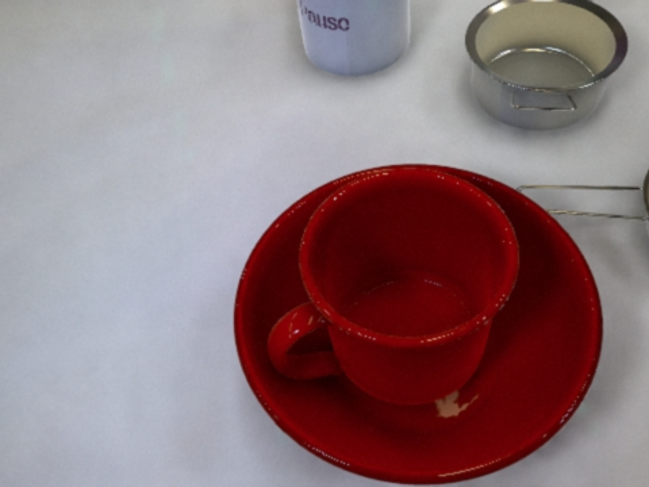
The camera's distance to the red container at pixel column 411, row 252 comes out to 34.3 centimeters.
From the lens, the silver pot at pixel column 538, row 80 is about 44.6 centimeters away.
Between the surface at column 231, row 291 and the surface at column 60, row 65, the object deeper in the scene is the surface at column 60, row 65.
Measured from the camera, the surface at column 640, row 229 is 36.8 centimeters away.
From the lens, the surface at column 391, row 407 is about 32.0 centimeters away.
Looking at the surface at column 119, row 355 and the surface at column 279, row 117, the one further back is the surface at column 279, row 117.
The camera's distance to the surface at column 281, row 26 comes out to 51.7 centimeters.
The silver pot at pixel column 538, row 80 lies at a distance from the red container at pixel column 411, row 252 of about 18.5 centimeters.
